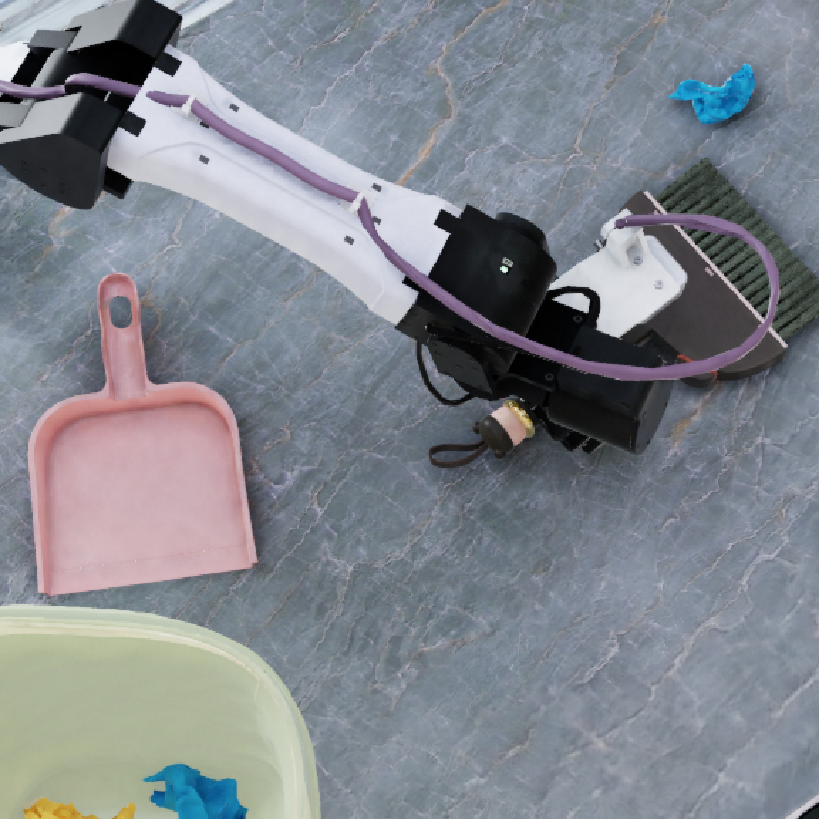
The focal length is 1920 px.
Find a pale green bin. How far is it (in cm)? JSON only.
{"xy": [94, 632], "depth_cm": 95.2}
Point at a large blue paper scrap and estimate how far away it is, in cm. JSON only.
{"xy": [201, 791], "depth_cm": 117.8}
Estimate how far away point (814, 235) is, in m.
1.348
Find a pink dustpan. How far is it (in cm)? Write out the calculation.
Pixel: (128, 518)
Edges: (107, 276), (149, 582)
Size in pixels = sqrt((149 - 107)**2 + (582 - 276)**2) = 309 px
Actual size ~ 20.7 cm
Distance = focal length * actual size / size in pixels = 1920 * 20.7 / 309 = 128.6 cm
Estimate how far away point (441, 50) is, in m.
1.389
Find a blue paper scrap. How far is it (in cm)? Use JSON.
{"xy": [737, 86], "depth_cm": 134.9}
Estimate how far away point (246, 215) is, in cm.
103.3
